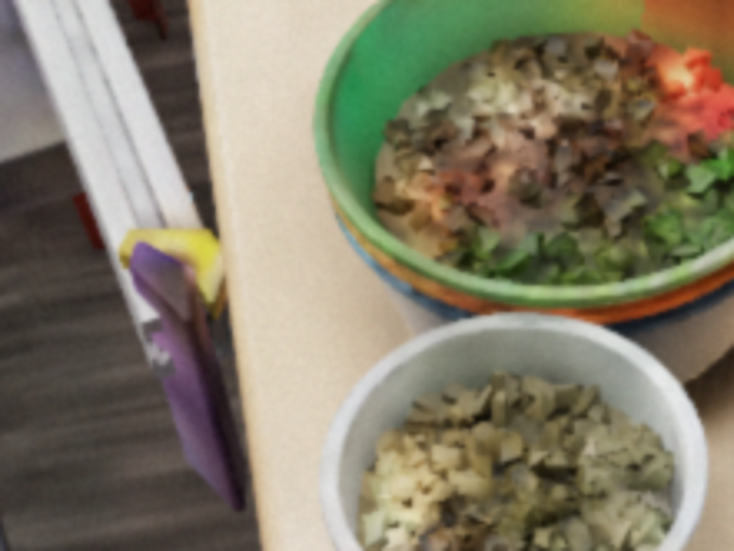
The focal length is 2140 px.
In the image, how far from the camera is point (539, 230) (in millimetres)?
531

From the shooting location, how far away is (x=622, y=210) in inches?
20.73

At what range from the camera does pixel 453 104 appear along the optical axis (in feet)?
1.846

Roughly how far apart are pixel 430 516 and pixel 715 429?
0.315 ft

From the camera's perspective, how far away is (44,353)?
75.85 inches

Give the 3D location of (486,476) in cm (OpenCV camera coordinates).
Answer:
(2.7, 4.5, 48.2)

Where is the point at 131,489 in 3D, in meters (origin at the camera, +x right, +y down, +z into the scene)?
(-0.196, 0.179, 1.824)

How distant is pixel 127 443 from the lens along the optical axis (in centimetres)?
185.5

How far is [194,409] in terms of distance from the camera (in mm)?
644

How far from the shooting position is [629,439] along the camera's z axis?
1.584ft

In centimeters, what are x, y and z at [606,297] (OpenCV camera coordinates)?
(5.4, 0.5, 48.4)

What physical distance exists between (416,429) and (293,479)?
5.8 centimetres

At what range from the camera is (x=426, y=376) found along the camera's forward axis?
49.4 centimetres

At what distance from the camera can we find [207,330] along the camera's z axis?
627 mm

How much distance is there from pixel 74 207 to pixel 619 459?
1.588 metres
